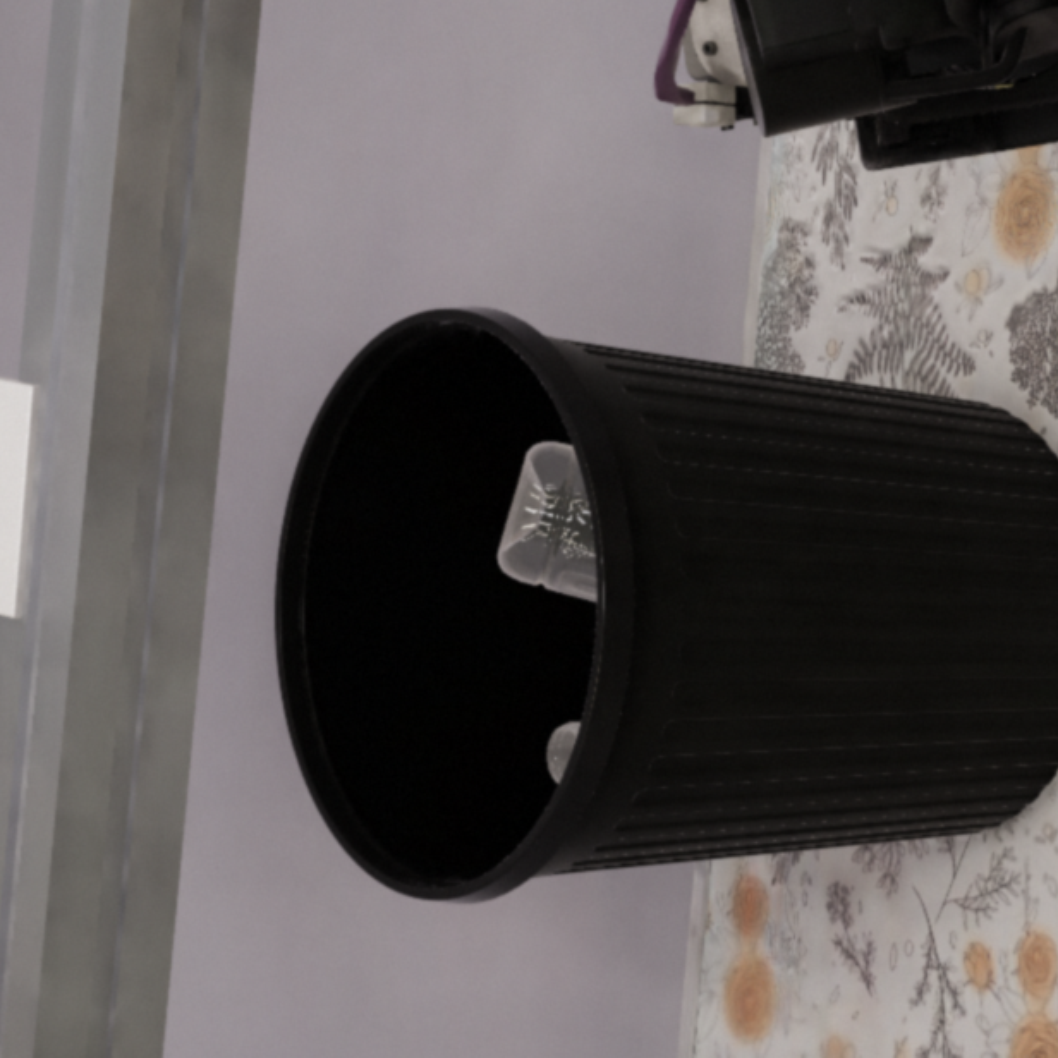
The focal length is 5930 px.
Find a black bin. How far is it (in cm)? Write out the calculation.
Location: (747, 565)
Edges: (637, 866), (733, 366)
Size in pixels = √((733 − 637)² + (866 − 366)²) = 509 px
Actual size ≈ 20.8 cm
Distance = focal length × actual size / size in pixels = 5930 × 20.8 / 509 = 242.3 cm
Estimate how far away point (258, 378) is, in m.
2.573
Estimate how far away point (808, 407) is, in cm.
242.1
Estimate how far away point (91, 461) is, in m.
1.245
